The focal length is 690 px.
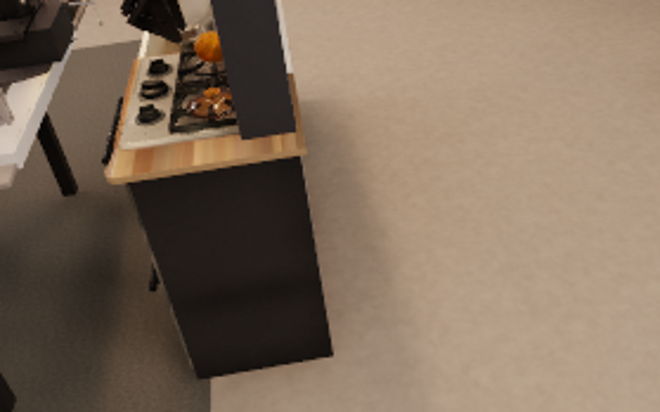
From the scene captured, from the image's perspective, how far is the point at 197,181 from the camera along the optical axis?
3.557ft

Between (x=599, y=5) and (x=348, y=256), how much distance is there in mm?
1522

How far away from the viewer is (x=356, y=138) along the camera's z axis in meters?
1.964

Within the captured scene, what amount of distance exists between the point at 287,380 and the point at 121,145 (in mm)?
569

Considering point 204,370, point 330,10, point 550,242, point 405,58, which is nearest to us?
point 204,370

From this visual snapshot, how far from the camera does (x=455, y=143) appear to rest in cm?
189.3

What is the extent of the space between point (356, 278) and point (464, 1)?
4.900ft

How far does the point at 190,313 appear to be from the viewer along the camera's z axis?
126.2 centimetres

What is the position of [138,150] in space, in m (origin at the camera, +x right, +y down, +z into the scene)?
(-0.288, -0.086, 1.058)

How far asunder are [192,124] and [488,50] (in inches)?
58.39

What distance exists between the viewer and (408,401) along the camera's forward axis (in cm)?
128.6

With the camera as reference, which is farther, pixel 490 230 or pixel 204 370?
pixel 490 230

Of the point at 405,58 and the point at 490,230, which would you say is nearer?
the point at 490,230

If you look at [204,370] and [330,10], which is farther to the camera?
[330,10]

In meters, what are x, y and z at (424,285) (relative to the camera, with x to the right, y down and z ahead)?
(0.207, 0.168, 1.502)

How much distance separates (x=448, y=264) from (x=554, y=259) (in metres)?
0.232

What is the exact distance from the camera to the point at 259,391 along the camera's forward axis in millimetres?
1341

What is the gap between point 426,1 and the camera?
2.641 m

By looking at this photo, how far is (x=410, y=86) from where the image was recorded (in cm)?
215.5

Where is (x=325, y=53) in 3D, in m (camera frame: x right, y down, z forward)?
(-0.012, -0.534, 2.391)

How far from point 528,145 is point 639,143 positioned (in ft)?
0.940

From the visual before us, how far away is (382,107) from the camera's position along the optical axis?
6.812 ft

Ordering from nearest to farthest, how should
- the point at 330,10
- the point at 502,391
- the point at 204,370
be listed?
the point at 502,391 → the point at 204,370 → the point at 330,10
